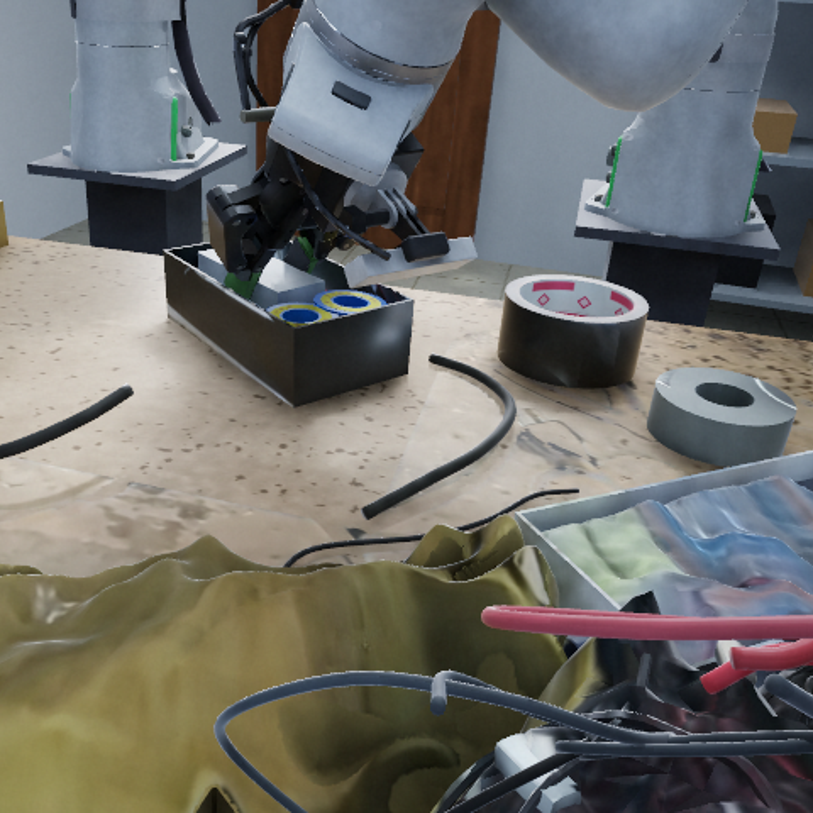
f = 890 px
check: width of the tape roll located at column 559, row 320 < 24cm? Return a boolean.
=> True
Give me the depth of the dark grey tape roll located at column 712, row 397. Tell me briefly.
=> 56.4cm, roughly.
